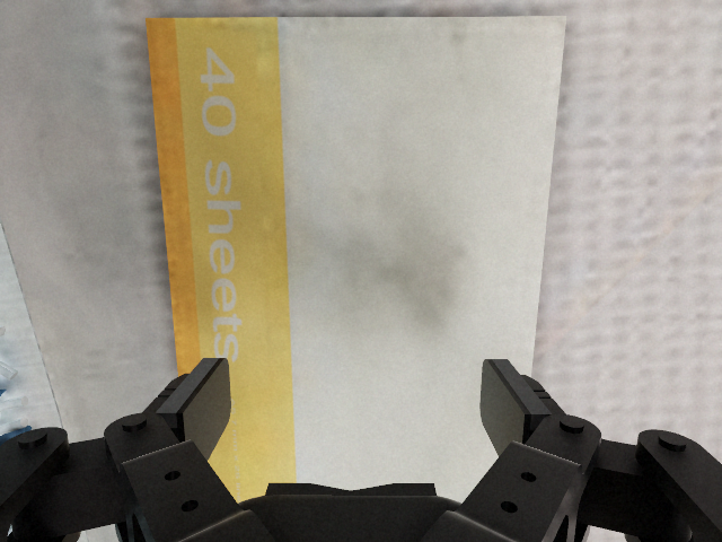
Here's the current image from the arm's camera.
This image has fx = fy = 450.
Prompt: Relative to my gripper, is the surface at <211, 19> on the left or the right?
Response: left

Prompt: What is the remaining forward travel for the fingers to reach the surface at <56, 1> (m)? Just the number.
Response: 0.042

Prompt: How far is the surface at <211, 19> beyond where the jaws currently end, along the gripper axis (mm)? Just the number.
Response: 35

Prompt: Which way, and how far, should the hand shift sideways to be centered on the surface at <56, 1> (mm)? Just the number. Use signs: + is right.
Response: -109

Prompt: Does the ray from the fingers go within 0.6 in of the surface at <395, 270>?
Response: No

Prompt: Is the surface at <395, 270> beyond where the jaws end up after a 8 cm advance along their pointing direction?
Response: No

